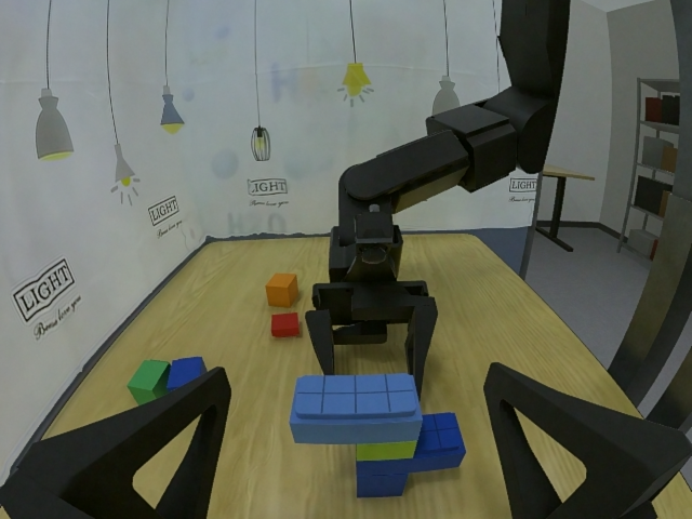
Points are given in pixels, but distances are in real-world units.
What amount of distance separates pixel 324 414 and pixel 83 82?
48.2 cm

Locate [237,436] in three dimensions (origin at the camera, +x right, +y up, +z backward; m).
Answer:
(-0.091, -0.147, -0.217)

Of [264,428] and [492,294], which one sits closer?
[264,428]

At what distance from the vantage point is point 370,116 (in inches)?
21.02

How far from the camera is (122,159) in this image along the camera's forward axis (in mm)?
364

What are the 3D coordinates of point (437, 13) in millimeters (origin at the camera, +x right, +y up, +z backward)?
(176, 474, -443)

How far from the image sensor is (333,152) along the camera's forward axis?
1.876 feet

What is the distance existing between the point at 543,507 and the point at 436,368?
0.232 m

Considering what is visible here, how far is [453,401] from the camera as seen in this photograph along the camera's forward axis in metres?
0.246

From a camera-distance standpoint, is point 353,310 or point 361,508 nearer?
point 361,508

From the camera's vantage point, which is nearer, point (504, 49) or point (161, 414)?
point (161, 414)

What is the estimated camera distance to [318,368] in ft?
0.974

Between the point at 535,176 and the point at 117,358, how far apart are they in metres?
0.854

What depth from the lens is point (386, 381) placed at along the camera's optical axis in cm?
15.0

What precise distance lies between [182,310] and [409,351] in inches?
12.45

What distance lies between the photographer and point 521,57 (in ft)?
1.015

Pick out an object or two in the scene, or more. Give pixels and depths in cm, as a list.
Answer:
- light blue brick (393, 400): 13.7 cm
- orange brick (280, 294): 39.5 cm
- red brick (289, 325): 34.1 cm
- lime green brick (403, 449): 14.1 cm

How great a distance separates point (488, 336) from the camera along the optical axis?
1.071ft
